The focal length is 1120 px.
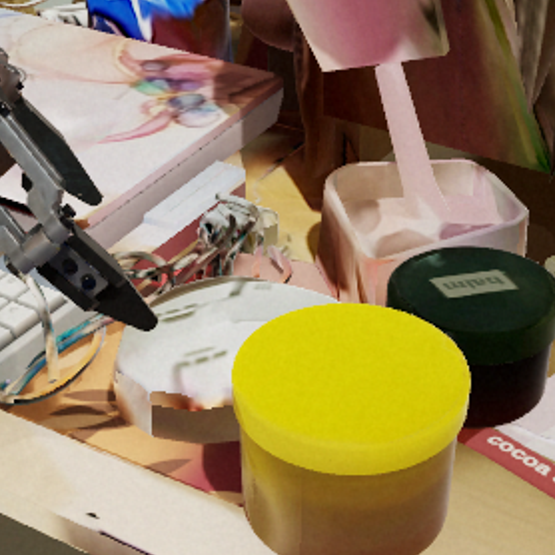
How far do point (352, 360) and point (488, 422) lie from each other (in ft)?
0.322

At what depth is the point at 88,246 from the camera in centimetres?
40.7

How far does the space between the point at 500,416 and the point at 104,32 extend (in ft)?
1.493

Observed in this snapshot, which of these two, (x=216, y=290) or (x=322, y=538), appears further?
(x=216, y=290)

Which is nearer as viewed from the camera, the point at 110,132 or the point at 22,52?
the point at 110,132

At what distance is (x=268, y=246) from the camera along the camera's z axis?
63.8 cm

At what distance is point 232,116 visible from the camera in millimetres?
707

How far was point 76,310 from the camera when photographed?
1.897 feet

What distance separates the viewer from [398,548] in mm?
440

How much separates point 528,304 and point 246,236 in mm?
190

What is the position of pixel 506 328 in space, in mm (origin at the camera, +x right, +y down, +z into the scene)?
(100, 22, 486)

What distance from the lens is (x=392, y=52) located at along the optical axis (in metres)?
0.593

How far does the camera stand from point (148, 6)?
80.6 centimetres

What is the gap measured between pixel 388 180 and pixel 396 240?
0.045 m

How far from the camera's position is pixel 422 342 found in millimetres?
456

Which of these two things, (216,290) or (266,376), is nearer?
(266,376)

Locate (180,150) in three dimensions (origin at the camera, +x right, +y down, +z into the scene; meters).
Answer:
(-0.057, -0.074, 0.665)
